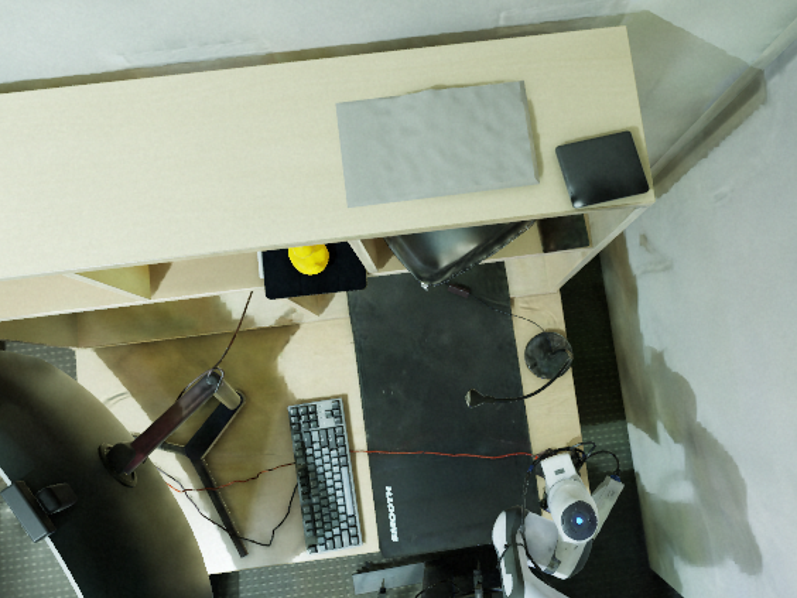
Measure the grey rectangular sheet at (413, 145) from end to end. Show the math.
Physical size ≈ 25.1 cm
Edges: (342, 154), (531, 131)
Apparent size = √((531 - 342)² + (154 - 131)²) = 190 px
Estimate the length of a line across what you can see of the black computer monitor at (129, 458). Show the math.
Physical size ≈ 49.0 cm
Edges: (22, 528), (234, 390)
Apparent size = √((234 - 22)² + (528 - 390)²) = 253 px
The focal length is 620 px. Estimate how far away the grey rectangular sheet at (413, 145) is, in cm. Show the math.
Distance from the camera = focal length · physical size / apparent size = 620 · 25.1 / 190 = 81.9 cm
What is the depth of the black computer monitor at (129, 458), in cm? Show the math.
Distance from the camera = focal length · physical size / apparent size = 620 · 49.0 / 253 = 120.1 cm
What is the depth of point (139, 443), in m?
1.181
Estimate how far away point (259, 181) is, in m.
0.817
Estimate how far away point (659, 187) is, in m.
1.697
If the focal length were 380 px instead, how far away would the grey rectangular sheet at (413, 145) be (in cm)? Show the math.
Distance from the camera = focal length · physical size / apparent size = 380 · 25.1 / 190 = 50.2 cm
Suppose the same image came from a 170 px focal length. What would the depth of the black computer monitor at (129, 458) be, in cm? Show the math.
Distance from the camera = focal length · physical size / apparent size = 170 · 49.0 / 253 = 32.9 cm
